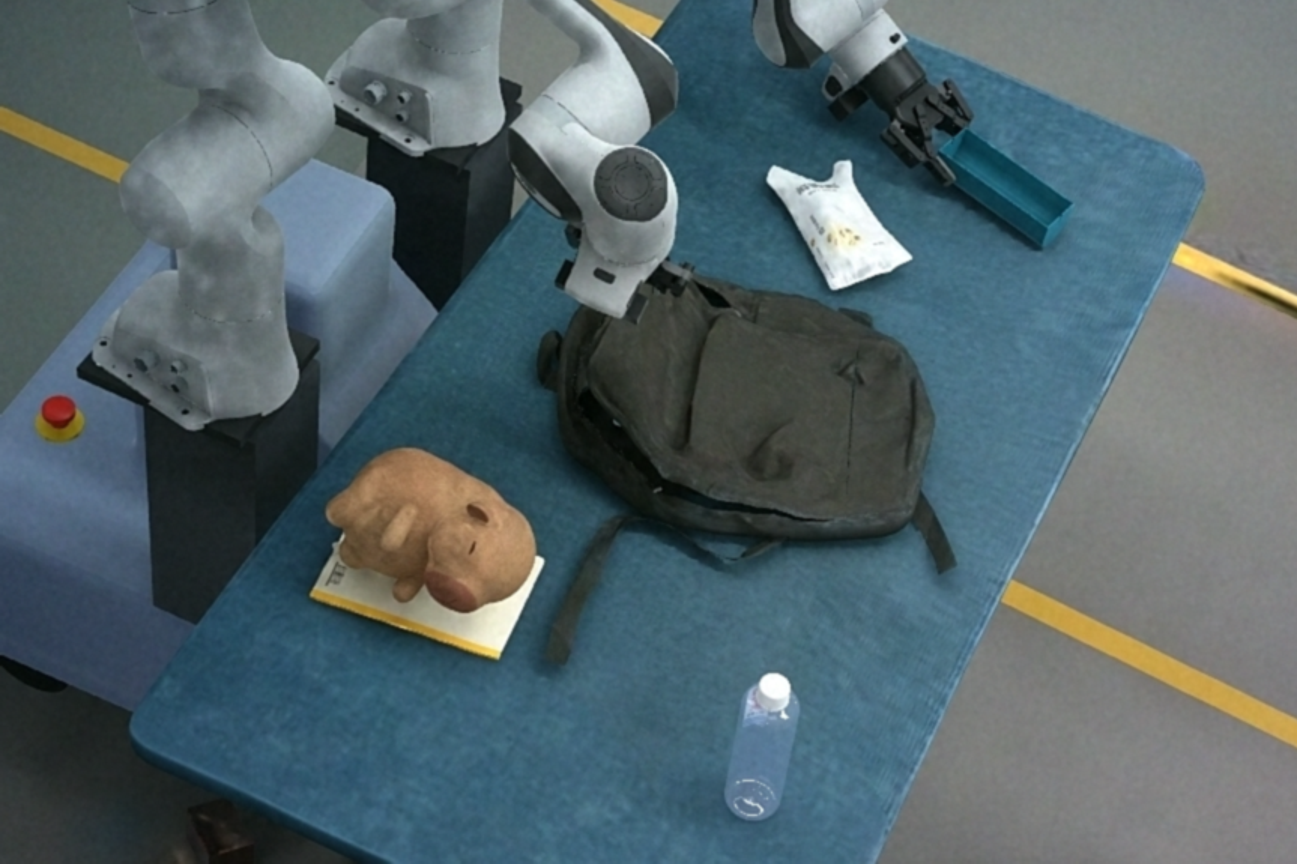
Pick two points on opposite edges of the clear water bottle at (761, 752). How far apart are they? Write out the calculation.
Physical size ≈ 5.7 cm
Edges: (732, 747), (789, 758)
Apparent size = √((789 − 732)² + (758 − 747)²) = 58 px
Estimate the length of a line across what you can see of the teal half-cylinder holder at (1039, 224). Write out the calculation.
Physical size ≈ 17.9 cm
Edges: (945, 144), (1062, 227)
Apparent size = √((1062 − 945)² + (227 − 144)²) = 143 px
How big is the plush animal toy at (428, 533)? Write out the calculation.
Physical size ≈ 20.0 cm
Edges: (353, 481), (515, 593)
Apparent size = √((515 − 353)² + (593 − 481)²) = 197 px
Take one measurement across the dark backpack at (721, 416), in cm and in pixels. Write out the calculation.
Physical size ≈ 42.0 cm
Edges: (556, 406), (933, 430)
Apparent size = √((933 − 556)² + (430 − 406)²) = 378 px
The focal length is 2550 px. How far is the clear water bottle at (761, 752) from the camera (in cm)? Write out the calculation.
Depth = focal length × physical size / apparent size = 2550 × 5.7 / 58 = 250.6 cm
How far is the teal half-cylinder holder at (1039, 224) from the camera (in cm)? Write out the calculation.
Depth = focal length × physical size / apparent size = 2550 × 17.9 / 143 = 319.2 cm
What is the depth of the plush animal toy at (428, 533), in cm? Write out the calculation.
Depth = focal length × physical size / apparent size = 2550 × 20.0 / 197 = 258.9 cm
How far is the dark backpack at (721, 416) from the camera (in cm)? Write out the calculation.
Depth = focal length × physical size / apparent size = 2550 × 42.0 / 378 = 283.3 cm
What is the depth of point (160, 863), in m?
3.287
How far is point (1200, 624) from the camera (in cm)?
380.5
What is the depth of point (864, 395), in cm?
289.8
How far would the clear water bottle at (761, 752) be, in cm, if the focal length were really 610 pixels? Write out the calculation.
Depth = focal length × physical size / apparent size = 610 × 5.7 / 58 = 59.9 cm
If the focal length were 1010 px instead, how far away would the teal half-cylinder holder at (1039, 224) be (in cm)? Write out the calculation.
Depth = focal length × physical size / apparent size = 1010 × 17.9 / 143 = 126.4 cm
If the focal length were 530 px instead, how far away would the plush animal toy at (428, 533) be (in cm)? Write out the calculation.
Depth = focal length × physical size / apparent size = 530 × 20.0 / 197 = 53.8 cm
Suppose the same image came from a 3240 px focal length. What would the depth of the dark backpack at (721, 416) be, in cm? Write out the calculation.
Depth = focal length × physical size / apparent size = 3240 × 42.0 / 378 = 360.0 cm
